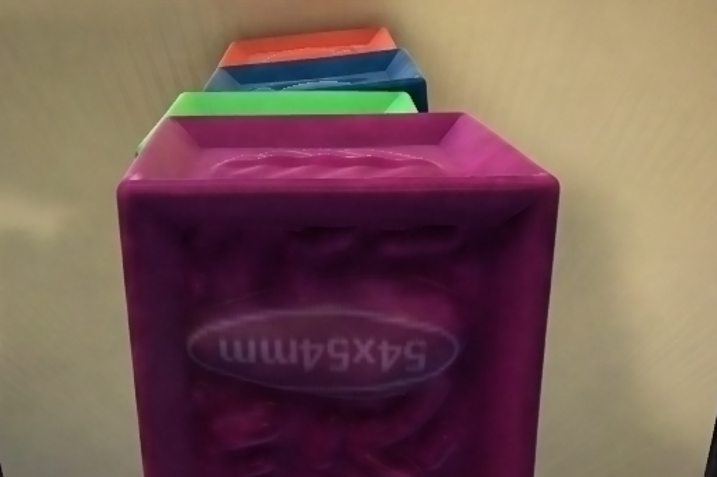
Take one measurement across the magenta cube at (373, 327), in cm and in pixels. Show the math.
Real span ≈ 5.4 cm
Opposite edges: (130, 333), (546, 324)
Apparent span = √((546 − 130)² + (333 − 324)²) = 416 px
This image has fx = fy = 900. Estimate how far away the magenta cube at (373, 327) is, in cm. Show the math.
Distance from the camera = focal length × real span ÷ apparent span = 900 × 5.4 ÷ 416 = 11.7 cm
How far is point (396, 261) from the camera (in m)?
0.118
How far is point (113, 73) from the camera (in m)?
0.315
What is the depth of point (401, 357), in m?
0.119
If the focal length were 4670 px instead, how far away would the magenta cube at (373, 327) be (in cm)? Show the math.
Distance from the camera = focal length × real span ÷ apparent span = 4670 × 5.4 ÷ 416 = 60.6 cm
